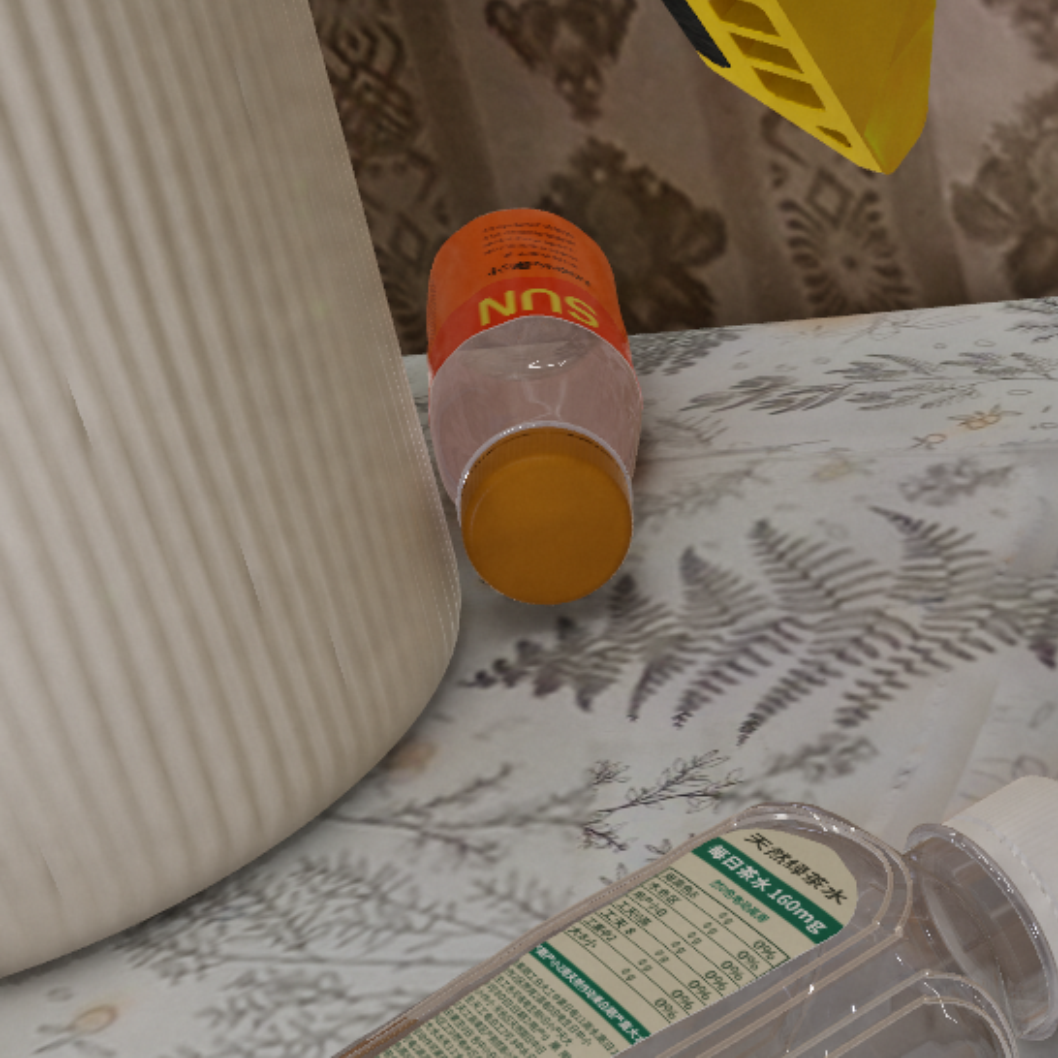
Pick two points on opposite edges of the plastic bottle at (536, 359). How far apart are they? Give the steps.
Actual size ~ 5.2 cm
Opposite edges: (428, 374), (629, 347)
Apparent size = sqrt((629 - 428)**2 + (374 - 347)**2) = 203 px
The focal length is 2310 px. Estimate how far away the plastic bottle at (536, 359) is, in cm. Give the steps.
Depth = focal length * actual size / apparent size = 2310 * 5.2 / 203 = 59.2 cm
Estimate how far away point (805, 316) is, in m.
0.72
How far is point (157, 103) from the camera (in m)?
0.43
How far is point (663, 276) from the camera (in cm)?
72.3
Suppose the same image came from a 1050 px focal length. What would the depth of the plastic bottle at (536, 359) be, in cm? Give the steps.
Depth = focal length * actual size / apparent size = 1050 * 5.2 / 203 = 26.9 cm
